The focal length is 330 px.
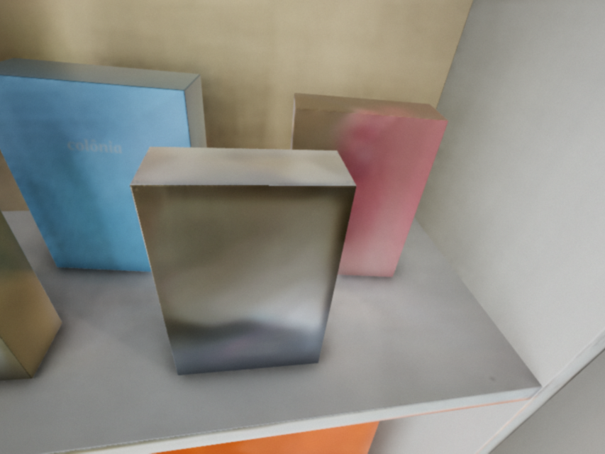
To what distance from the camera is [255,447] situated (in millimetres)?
307

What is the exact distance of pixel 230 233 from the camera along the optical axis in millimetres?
132

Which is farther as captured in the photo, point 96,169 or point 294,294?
point 96,169

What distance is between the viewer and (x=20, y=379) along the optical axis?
177 millimetres

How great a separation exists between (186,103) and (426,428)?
35.9 cm

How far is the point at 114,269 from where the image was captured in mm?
247

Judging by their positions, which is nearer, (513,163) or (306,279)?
(306,279)

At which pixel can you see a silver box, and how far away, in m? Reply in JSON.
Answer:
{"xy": [224, 289], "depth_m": 0.151}

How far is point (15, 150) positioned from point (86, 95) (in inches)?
2.35

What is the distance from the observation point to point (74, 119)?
17.9 cm

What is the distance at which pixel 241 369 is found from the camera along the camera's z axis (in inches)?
7.59

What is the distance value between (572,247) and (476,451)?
183 mm

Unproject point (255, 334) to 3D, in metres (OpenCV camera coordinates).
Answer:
(-0.025, 0.057, 0.175)

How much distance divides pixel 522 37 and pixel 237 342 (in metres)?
0.257

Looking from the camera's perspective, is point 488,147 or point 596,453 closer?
point 488,147

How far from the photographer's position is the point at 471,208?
262 millimetres

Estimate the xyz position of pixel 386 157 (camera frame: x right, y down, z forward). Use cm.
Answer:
(5.2, -4.3, 20.5)

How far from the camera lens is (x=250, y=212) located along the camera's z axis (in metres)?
0.128
